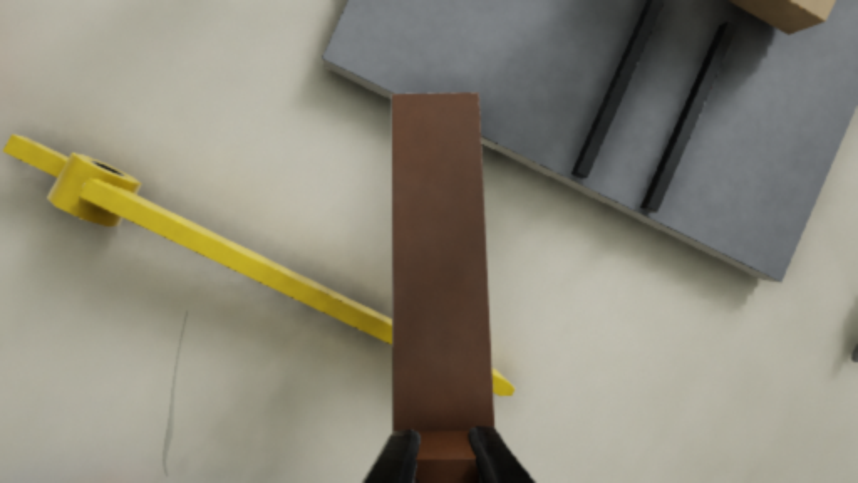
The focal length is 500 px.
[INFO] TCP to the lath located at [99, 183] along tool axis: 42 mm
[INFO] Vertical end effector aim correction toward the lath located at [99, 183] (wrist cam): up
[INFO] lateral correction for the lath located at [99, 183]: left
